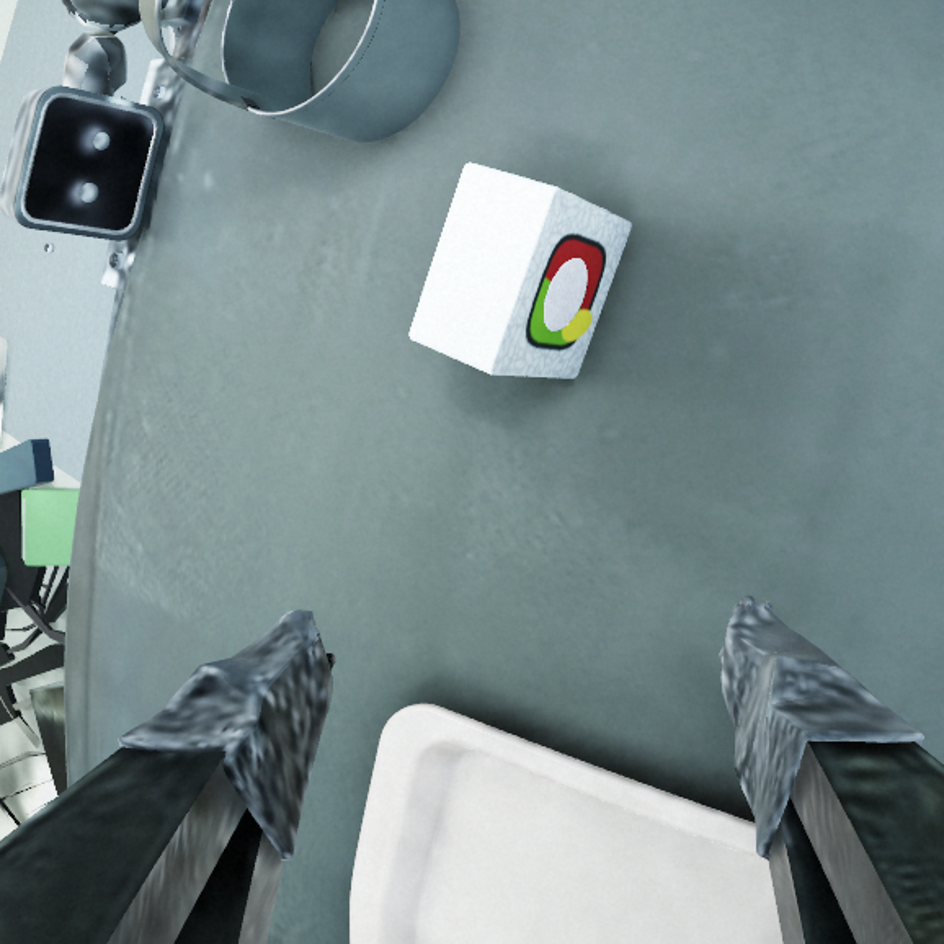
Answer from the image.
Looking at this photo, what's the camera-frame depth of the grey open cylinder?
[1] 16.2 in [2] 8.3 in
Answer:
[2] 8.3 in
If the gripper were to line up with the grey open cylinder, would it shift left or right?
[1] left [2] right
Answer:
[1] left
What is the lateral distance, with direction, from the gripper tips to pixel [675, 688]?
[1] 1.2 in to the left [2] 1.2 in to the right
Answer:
[2] 1.2 in to the right
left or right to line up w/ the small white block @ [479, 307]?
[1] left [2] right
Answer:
[1] left
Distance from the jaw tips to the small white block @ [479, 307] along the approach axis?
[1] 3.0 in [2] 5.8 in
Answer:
[1] 3.0 in
